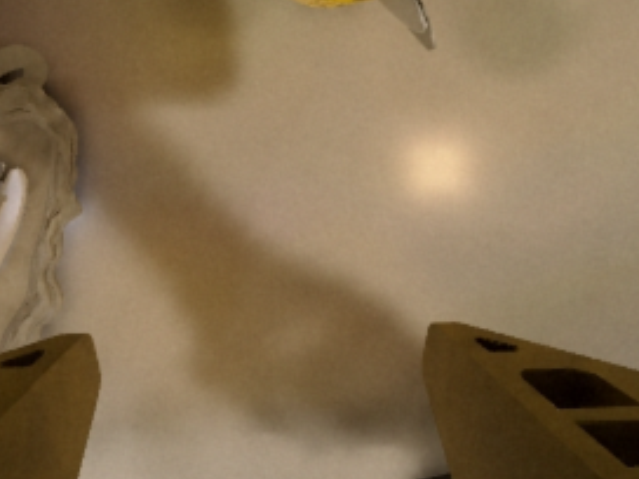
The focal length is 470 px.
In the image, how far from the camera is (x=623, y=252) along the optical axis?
321 millimetres

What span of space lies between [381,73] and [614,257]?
0.622 feet

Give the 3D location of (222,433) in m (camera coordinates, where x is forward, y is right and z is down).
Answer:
(0.360, -0.074, 0.139)

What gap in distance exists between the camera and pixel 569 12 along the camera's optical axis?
0.855 feet

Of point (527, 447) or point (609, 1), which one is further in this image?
point (609, 1)

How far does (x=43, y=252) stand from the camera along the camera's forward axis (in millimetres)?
284

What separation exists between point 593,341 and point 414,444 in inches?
5.59

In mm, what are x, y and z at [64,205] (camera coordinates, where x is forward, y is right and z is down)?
(276, -158, -21)

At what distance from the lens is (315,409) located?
0.356 m

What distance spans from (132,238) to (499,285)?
23.9 centimetres

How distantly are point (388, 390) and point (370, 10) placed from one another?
9.94 inches

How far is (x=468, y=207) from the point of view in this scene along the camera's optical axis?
11.90 inches

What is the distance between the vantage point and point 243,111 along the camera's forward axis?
10.59 inches

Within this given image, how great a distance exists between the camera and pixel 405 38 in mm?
260

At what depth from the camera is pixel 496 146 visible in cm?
28.8

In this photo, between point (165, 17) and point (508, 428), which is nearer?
point (508, 428)

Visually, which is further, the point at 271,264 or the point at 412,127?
the point at 271,264
